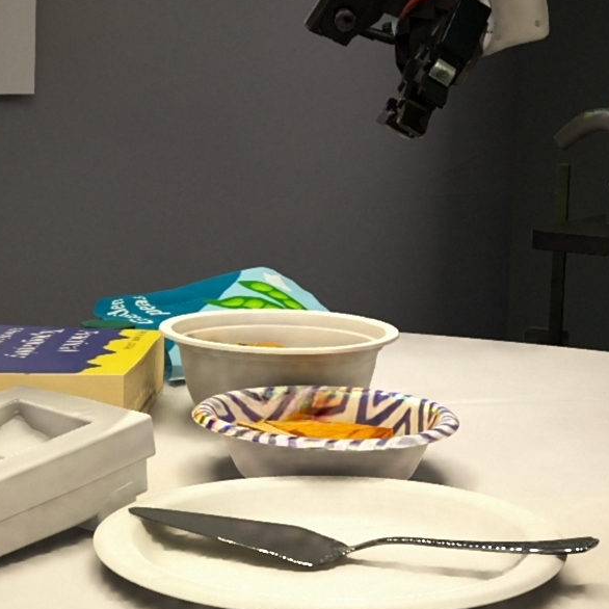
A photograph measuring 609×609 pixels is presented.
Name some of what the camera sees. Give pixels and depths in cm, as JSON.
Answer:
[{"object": "metal utensil", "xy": [329, 549], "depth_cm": 81.6}]

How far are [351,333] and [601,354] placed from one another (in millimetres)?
318

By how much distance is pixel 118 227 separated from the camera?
9.988ft

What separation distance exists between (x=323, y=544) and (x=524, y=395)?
425 millimetres

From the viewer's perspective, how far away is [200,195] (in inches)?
126.72

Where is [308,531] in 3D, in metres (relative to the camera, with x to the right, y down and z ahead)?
(0.002, 0.112, 0.836)

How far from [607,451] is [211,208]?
224.0 centimetres

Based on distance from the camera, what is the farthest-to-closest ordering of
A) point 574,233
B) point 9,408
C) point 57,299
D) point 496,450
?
point 57,299
point 574,233
point 496,450
point 9,408

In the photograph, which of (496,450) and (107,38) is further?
(107,38)

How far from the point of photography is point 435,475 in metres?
0.99

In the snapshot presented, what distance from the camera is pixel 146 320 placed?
1278 mm

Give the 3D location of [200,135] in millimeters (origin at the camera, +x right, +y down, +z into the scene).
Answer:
(-196, -316, 3199)

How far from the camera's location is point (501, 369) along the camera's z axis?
1314 millimetres

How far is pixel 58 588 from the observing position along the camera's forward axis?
0.76 meters

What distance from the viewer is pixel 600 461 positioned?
3.380ft

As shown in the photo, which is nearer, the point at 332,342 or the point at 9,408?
the point at 9,408

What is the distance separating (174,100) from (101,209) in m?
0.27

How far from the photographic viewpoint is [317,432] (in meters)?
0.98
